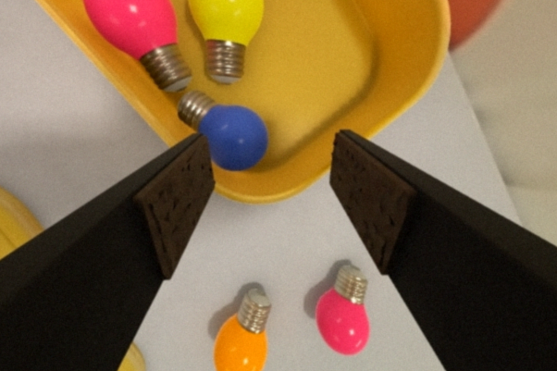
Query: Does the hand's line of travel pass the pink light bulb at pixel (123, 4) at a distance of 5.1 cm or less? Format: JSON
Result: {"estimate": false}
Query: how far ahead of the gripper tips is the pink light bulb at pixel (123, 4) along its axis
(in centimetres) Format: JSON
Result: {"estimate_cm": 4}
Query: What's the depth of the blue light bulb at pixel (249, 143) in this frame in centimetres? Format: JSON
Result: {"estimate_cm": 11}
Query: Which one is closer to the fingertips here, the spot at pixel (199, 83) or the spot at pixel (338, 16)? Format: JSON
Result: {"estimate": "spot at pixel (199, 83)"}
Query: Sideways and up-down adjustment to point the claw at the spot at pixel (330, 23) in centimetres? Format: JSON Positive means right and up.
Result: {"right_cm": 5, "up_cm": 7}
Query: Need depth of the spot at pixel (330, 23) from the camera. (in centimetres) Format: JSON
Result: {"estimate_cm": 15}
